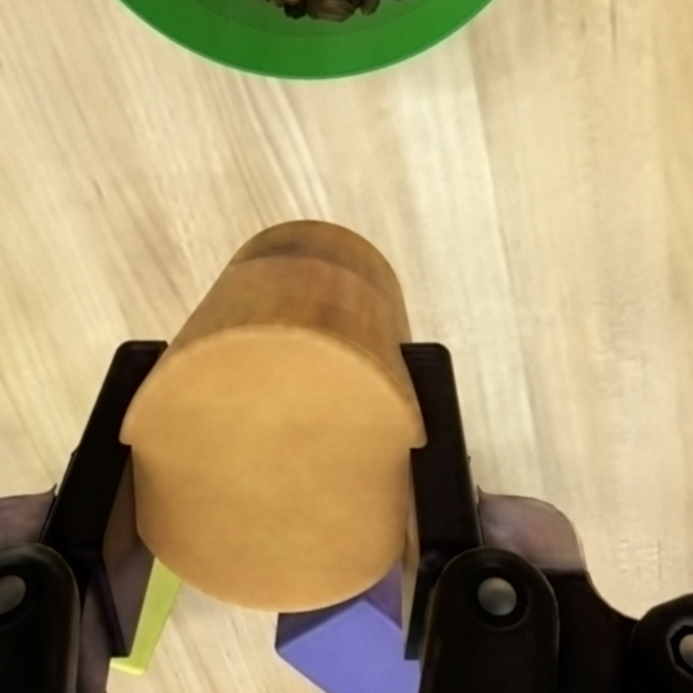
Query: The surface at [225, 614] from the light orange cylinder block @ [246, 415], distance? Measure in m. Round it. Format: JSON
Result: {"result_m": 0.30}
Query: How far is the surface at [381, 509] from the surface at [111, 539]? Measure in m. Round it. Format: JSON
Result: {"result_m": 0.03}
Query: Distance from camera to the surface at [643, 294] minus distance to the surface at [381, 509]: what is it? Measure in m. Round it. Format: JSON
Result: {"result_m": 0.19}
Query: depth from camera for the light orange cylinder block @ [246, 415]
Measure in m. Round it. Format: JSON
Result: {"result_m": 0.11}
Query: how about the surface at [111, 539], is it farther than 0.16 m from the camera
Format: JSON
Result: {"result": false}
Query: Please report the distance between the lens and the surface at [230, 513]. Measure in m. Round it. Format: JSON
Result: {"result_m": 0.11}
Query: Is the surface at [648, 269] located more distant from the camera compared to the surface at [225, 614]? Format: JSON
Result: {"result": false}
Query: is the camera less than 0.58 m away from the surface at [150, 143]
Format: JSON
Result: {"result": true}
